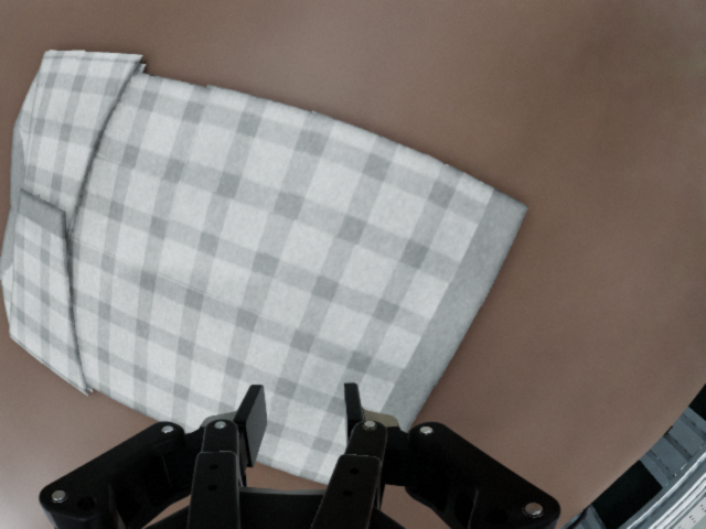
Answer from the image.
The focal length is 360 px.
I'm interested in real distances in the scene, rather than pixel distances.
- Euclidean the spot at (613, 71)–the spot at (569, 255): 146 mm
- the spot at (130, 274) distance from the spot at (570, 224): 315 mm
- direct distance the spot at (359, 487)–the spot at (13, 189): 362 mm
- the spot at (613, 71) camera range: 185 mm
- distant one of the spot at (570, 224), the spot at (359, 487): the spot at (570, 224)
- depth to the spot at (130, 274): 225 mm
